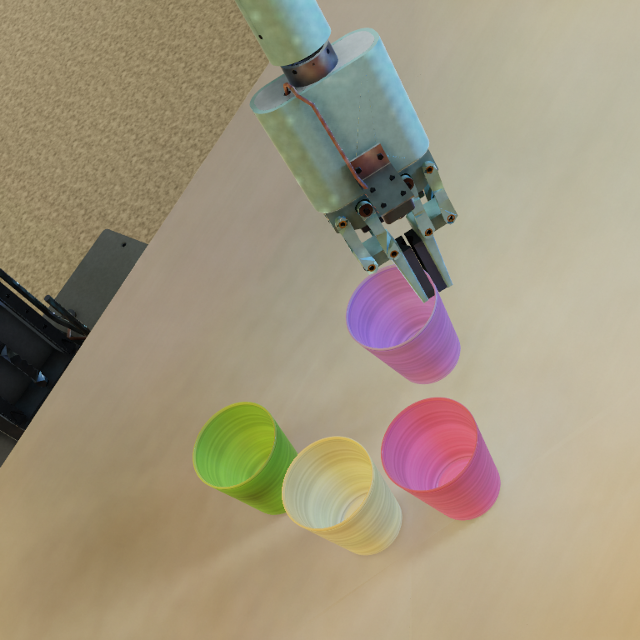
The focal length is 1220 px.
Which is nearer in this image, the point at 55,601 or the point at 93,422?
the point at 55,601

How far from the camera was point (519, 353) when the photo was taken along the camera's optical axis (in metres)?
1.006

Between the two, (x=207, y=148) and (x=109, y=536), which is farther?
(x=207, y=148)

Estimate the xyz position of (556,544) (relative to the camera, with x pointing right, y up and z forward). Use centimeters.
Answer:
(17.5, -16.6, 90.6)

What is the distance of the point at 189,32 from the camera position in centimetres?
272.6

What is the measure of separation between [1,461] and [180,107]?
1.084 meters

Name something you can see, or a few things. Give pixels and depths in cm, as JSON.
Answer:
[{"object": "pink plastic cup", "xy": [442, 457], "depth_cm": 96.9}, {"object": "yellow plastic cup", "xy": [313, 492], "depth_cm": 96.9}, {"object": "green plastic cup", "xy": [246, 469], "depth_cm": 104.8}]

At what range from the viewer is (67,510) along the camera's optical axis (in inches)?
44.99

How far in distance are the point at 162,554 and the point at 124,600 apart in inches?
1.97

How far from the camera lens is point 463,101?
118.3cm

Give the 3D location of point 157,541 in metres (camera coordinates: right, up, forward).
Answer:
(-0.142, -0.194, 1.076)

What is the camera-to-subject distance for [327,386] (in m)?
1.079

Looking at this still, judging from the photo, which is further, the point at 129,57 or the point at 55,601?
the point at 129,57

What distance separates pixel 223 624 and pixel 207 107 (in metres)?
1.717

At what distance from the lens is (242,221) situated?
1236 millimetres

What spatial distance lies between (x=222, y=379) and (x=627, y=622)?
0.447 metres

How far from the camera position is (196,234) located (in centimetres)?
125.8

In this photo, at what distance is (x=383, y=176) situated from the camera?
2.808 feet
